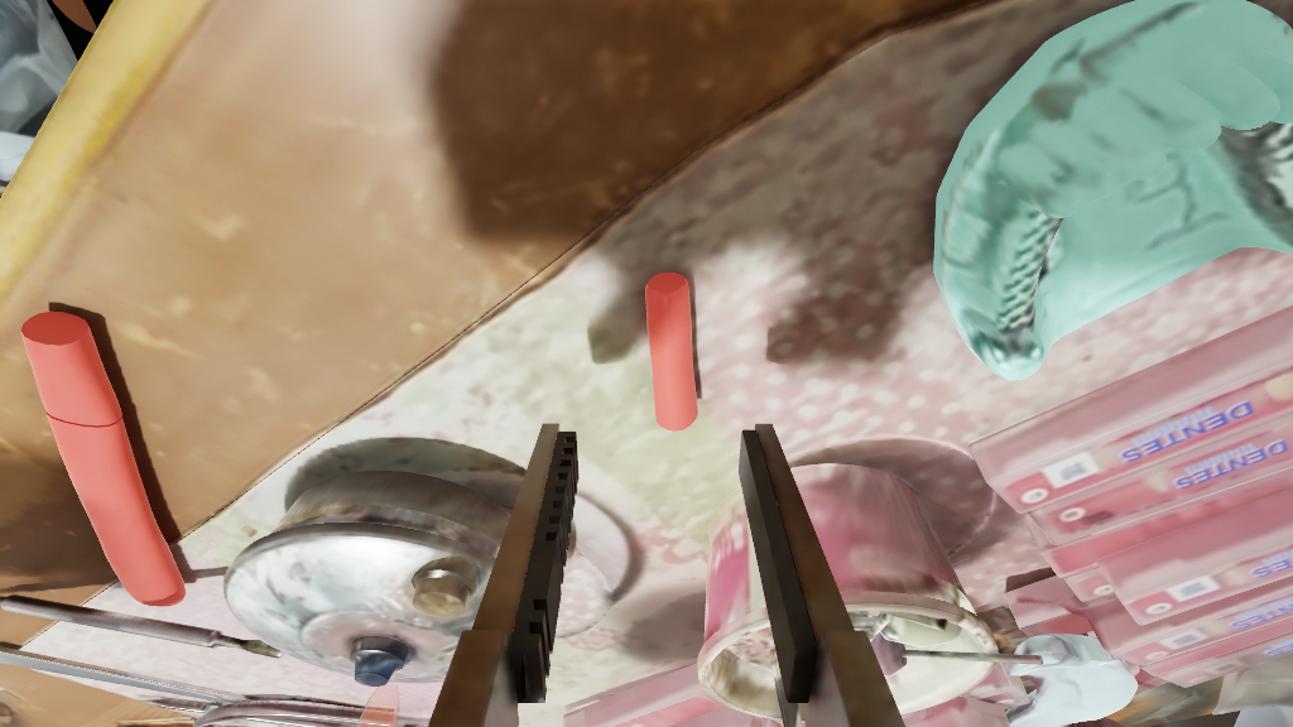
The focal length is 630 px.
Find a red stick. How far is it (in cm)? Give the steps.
Pixel: (113, 511)
Opposite edges: (88, 516), (146, 495)
Apparent span = sqrt((146 - 88)^2 + (516 - 495)^2) = 62 px
Real span ≈ 1.8 cm
Distance from the camera = focal length * real span / apparent span = 630 * 1.8 / 62 = 18.3 cm
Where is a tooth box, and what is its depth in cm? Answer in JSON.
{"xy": [1115, 537], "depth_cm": 18.7}
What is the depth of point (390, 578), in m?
0.163
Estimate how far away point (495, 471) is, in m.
0.187
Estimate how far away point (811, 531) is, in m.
0.104
